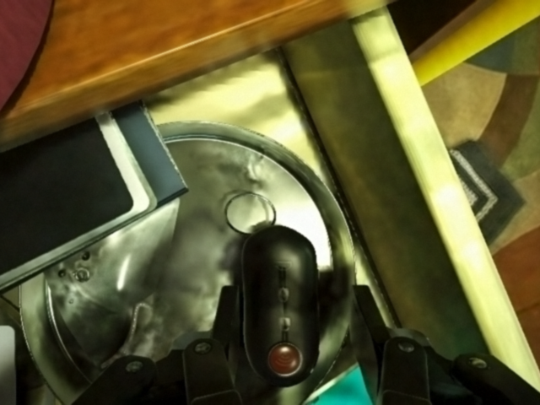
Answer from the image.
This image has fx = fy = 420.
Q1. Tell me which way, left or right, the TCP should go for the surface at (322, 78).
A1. Should be right.

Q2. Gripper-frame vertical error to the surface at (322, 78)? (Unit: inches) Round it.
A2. Roughly 3 inches up.

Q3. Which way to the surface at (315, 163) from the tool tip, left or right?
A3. I'm going with right.

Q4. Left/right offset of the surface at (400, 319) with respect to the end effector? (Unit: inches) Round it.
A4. It's 2 inches to the right.

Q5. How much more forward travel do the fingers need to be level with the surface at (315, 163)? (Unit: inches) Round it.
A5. I'd say 2 inches.

